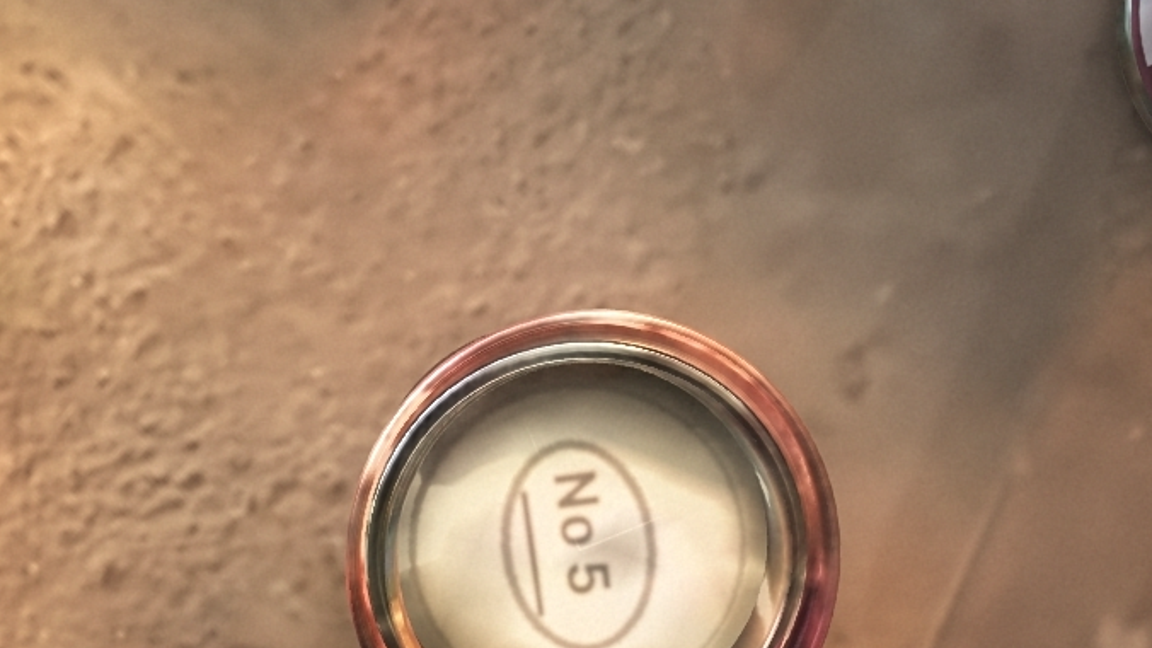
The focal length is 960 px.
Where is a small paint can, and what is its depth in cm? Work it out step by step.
Position in the image: (588, 534)
Edges: (346, 557), (840, 557)
Apparent size = 840 − 346 = 494 px
True size ≈ 8.0 cm
Depth = focal length × true size / apparent size = 960 × 8.0 / 494 = 15.5 cm
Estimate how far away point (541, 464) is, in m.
0.158
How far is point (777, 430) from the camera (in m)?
0.155
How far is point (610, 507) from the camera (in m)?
0.159
